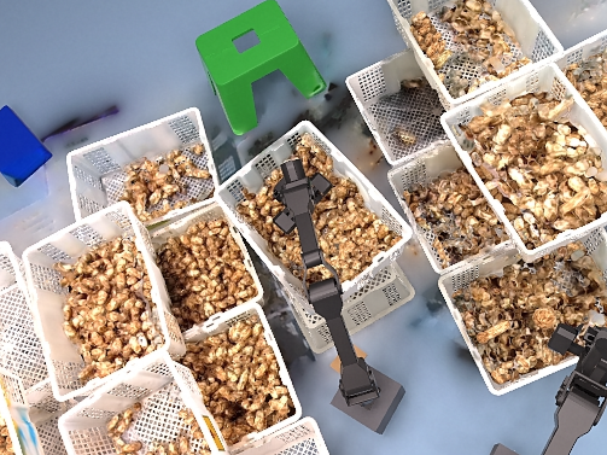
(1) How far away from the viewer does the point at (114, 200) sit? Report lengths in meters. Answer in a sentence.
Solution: The point at (114, 200) has a depth from the camera of 2.27 m.
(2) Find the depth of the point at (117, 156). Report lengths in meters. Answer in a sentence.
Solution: The image puts the point at (117, 156) at a depth of 2.23 m.
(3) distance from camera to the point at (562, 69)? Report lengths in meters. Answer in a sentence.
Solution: The point at (562, 69) lies at roughly 1.96 m from the camera.
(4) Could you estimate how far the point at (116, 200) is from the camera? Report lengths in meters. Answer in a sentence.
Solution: The point at (116, 200) is at a depth of 2.27 m.
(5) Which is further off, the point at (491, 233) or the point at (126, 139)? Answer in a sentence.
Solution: Of the point at (491, 233) and the point at (126, 139), the one farther from the camera is the point at (126, 139).
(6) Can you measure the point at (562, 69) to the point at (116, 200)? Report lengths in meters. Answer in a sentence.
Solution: The distance from the point at (562, 69) to the point at (116, 200) is 1.55 m.
